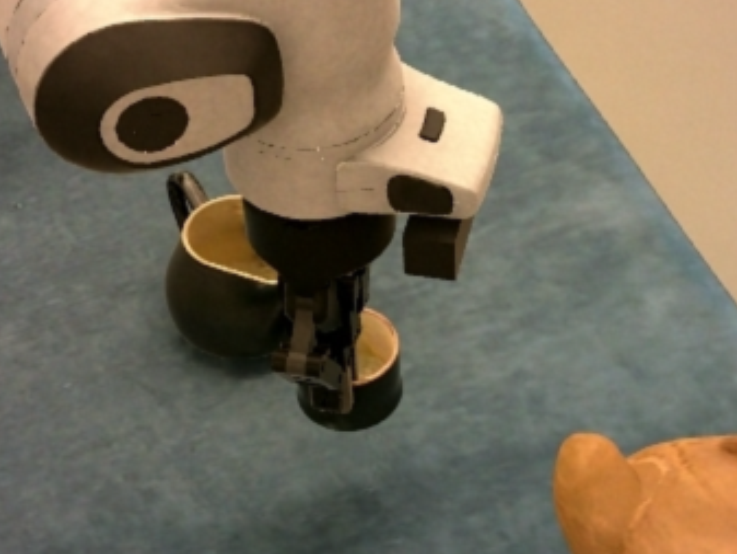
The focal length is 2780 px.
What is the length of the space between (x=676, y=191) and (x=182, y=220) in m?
1.204

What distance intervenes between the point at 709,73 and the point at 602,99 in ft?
0.393

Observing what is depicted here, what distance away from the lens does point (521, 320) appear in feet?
5.382

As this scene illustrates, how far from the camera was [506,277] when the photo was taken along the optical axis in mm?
1667

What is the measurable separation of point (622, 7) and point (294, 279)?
5.558ft

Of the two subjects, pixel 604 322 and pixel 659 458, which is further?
pixel 604 322

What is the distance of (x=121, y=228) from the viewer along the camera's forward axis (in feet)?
5.611

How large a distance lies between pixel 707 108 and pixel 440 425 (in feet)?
4.410

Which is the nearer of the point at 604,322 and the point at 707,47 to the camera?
the point at 604,322

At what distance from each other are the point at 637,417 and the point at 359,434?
0.159 metres

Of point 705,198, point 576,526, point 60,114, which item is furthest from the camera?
point 705,198

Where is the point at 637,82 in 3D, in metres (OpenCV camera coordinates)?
(0.281, -0.203, 2.901)

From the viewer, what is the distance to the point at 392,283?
1.667m

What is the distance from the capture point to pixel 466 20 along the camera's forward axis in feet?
6.021

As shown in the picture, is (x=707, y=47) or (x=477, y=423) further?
(x=707, y=47)

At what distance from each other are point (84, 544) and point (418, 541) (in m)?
0.185

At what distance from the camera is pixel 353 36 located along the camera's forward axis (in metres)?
1.232

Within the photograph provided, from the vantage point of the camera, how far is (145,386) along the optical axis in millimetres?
1617

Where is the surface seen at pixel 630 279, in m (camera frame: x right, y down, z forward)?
(0.157, 0.001, 1.661)

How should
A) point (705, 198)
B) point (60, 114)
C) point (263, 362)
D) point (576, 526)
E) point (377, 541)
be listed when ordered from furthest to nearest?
point (705, 198) > point (263, 362) > point (377, 541) > point (576, 526) > point (60, 114)

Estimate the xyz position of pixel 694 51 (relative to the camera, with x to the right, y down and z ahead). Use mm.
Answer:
(344, -238, 2931)

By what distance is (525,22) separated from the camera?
183.1cm

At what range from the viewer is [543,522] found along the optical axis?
1.532m
